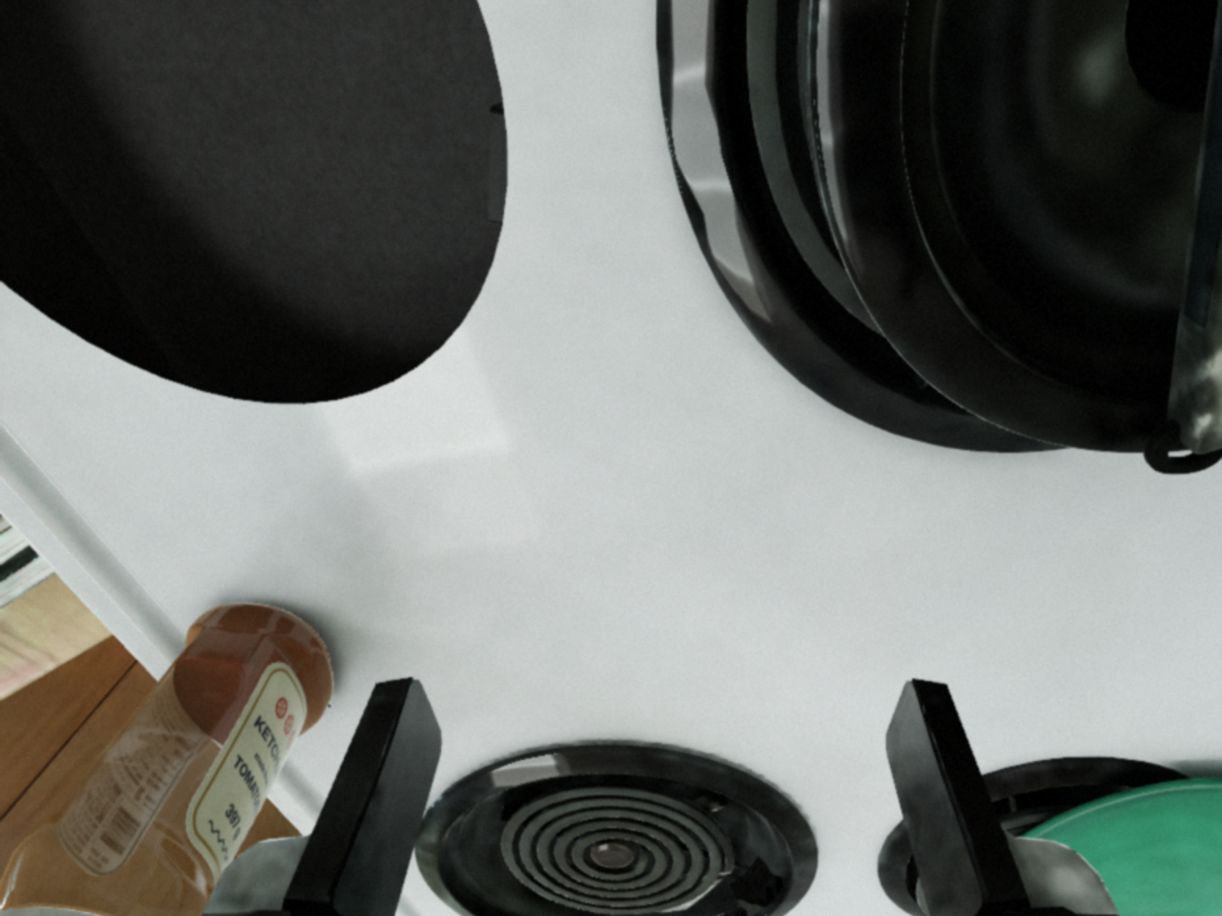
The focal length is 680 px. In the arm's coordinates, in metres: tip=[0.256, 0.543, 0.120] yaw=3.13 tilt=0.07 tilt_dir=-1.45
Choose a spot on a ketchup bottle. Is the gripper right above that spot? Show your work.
Ketchup bottle: at (269, 687)
Spot straight below the gripper: (670, 383)
Offset right in the image ≈ -0.163 m
Offset up in the image ≈ -0.117 m
Image right, in the arm's axes = (cos(yaw), sin(yaw)) = (cos(3.13), sin(3.13)) = (-1.000, 0.012)
Image up, in the arm's axes = (-sin(yaw), cos(yaw)) = (-0.012, -1.000)
Move = offset right × image right + offset up × image up = -0.163 × (-1.000, 0.012) + (-0.117) × (-0.012, -1.000) = (0.164, 0.115) m
Goal = tip + move = (0.256, 0.543) + (0.164, 0.115) = (0.420, 0.658) m
Distance to move = √(0.164² + 0.115²) = 0.200 m
Lined up (within 0.02 m)? 0.200 ≥ 0.02, so no
